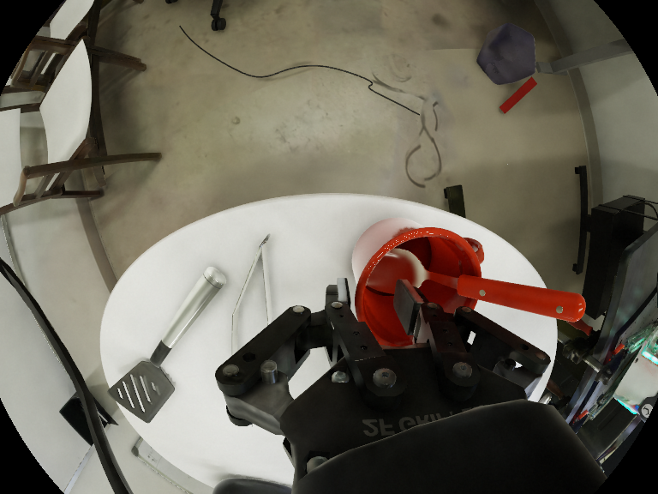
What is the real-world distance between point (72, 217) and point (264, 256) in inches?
52.87

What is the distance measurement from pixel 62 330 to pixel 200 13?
5.022 feet

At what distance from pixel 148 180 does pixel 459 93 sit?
4.632 feet

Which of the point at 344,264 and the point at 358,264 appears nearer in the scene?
the point at 358,264

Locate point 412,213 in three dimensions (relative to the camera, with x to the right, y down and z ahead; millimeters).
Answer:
(76, -30, 218)

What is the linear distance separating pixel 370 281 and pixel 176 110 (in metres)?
1.10

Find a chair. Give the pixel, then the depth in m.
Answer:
(73,147), 0.448 m

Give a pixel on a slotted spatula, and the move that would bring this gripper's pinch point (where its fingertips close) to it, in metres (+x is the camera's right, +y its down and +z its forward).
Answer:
(154, 371), offset (-0.273, 0.145, 0.094)

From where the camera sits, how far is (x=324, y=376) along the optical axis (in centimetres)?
7.5

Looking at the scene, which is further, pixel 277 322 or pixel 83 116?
pixel 83 116

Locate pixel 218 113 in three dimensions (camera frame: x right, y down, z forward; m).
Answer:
(-0.440, -0.532, 0.831)

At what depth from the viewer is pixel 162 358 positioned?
0.24 m

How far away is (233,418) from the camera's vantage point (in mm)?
70

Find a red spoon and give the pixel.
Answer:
(396,262)

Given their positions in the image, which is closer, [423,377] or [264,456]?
[423,377]

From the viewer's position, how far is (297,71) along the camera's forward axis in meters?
0.80

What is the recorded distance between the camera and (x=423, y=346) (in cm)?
9.1

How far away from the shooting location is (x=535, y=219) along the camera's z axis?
969 millimetres

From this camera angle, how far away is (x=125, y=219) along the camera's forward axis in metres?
0.93

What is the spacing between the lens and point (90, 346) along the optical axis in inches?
27.55
